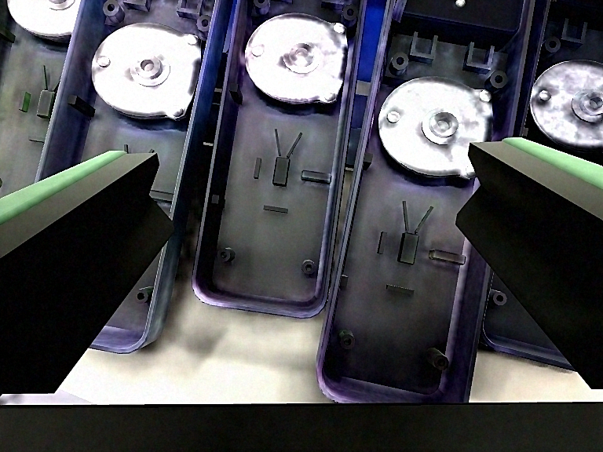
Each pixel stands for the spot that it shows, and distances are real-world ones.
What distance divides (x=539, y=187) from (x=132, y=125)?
16.9 cm

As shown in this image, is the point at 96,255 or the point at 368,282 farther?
the point at 368,282

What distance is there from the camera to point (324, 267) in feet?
0.544

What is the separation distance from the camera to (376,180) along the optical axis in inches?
6.48

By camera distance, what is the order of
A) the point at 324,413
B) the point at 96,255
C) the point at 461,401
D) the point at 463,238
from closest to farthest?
1. the point at 324,413
2. the point at 96,255
3. the point at 461,401
4. the point at 463,238

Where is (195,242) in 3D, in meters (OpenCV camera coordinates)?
(-0.056, 0.009, 0.187)

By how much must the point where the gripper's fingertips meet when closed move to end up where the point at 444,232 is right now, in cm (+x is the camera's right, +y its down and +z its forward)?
(6.3, 1.8, 6.4)

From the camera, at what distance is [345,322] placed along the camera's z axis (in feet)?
0.523

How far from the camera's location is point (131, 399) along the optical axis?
5.93 inches

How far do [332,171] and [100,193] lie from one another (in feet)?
0.422

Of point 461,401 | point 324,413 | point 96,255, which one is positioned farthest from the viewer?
point 461,401

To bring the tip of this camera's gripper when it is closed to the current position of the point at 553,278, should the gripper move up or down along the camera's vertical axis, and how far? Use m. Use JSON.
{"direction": "down", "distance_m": 0.023}

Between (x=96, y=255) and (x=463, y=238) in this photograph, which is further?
(x=463, y=238)

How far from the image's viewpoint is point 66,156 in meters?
0.160

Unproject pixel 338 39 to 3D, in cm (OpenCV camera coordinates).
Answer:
(1.8, -9.1, 17.1)

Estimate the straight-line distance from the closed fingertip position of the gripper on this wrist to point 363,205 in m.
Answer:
0.071

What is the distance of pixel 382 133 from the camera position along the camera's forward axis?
0.156 m

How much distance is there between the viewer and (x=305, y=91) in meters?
0.169

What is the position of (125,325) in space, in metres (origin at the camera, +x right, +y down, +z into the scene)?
(-0.080, 0.045, 0.159)

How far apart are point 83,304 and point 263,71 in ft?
0.471

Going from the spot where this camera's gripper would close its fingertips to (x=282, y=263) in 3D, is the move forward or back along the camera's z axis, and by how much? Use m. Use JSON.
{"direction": "forward", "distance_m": 0.076}

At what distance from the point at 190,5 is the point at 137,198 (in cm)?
13.2

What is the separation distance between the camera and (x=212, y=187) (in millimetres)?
160

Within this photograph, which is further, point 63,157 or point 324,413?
point 63,157

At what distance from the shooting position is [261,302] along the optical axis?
0.167 metres

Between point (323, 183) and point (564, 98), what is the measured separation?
0.123 metres

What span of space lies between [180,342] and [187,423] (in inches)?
6.15
